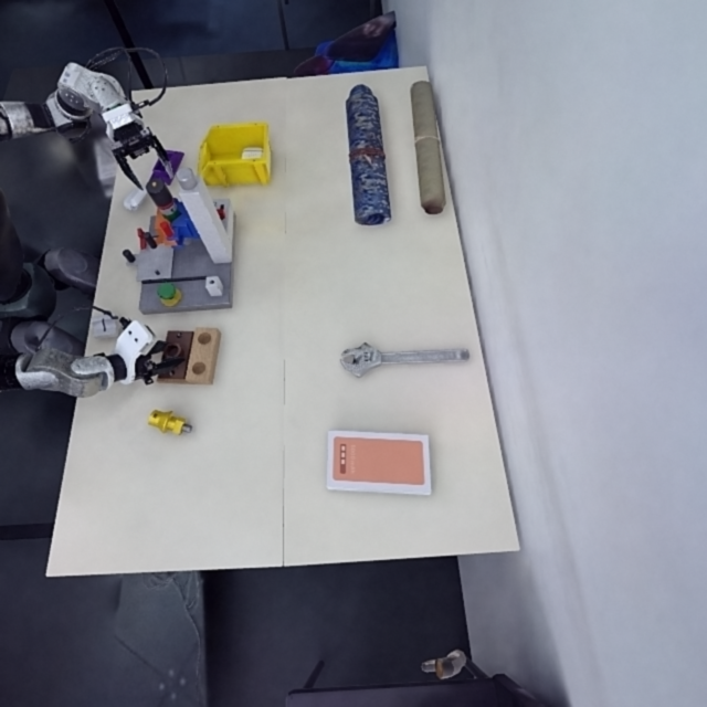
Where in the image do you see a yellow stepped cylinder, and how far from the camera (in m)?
[178, 425], 0.905 m

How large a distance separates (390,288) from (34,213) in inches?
73.23

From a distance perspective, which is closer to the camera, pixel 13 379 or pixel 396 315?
pixel 13 379

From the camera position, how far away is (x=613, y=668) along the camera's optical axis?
21.73 inches

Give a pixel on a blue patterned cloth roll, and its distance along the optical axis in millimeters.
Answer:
(365, 134), 1168 millimeters

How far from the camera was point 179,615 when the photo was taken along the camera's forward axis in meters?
1.47

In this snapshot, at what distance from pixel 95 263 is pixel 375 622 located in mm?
1275

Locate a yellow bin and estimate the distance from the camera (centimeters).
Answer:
(231, 143), 117.8 centimeters

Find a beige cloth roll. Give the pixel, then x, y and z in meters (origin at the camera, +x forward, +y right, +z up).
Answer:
(431, 160), at (1.130, 0.179, 0.443)

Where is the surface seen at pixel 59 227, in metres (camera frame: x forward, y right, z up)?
(2.079, -1.245, 0.535)

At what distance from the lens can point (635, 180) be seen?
0.44m

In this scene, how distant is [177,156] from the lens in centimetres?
120.2

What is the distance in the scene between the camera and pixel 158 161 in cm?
118.2

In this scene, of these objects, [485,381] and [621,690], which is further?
[485,381]

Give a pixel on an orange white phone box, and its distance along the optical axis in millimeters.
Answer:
(399, 474), 854 millimeters

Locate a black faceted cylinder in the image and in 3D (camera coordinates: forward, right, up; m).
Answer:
[156,192], at (0.859, -0.345, 0.281)

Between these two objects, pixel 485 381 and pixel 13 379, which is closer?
pixel 13 379

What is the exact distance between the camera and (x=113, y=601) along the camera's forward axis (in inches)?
58.71

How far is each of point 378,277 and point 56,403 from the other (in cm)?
136.0

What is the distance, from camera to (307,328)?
1.01m

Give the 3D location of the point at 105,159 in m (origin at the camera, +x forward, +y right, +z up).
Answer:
(2.226, -1.122, 0.877)

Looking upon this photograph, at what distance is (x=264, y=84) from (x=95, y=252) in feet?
3.70

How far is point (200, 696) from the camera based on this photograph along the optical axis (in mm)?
1385
